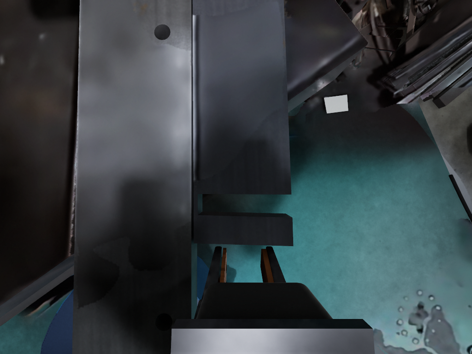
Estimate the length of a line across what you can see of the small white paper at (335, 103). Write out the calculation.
Actual size ≈ 10.6 cm
Opposite edges: (325, 105), (347, 102)
Size in the image = √((347 - 325)² + (105 - 102)²) = 22 px
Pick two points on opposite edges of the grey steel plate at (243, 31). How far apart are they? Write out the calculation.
Actual size ≈ 5.5 cm
Opposite edges: (193, 123), (288, 122)
Size in the image = √((288 - 193)² + (123 - 122)²) = 95 px
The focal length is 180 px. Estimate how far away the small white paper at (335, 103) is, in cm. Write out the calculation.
Depth = focal length × actual size / size in the image = 180 × 10.6 / 22 = 86.7 cm
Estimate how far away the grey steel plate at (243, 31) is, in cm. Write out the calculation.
Depth = focal length × actual size / size in the image = 180 × 5.5 / 95 = 10.4 cm
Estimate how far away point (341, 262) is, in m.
0.854
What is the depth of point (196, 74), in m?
0.108
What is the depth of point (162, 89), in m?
0.108
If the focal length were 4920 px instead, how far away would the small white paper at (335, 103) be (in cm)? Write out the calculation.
Depth = focal length × actual size / size in the image = 4920 × 10.6 / 22 = 2370.5 cm
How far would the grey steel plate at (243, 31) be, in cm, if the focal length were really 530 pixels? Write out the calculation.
Depth = focal length × actual size / size in the image = 530 × 5.5 / 95 = 30.7 cm
